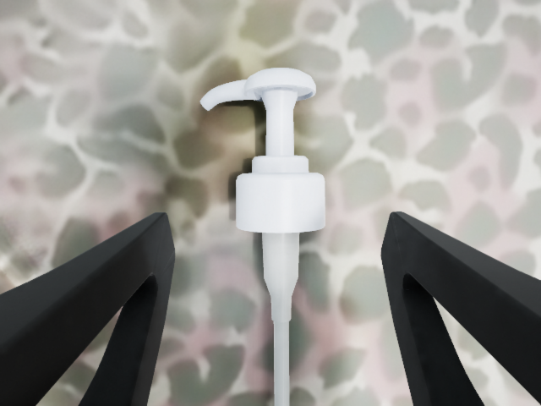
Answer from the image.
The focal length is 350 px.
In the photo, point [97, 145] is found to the left of the gripper.
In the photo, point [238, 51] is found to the left of the gripper.
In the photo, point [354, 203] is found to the right of the gripper.
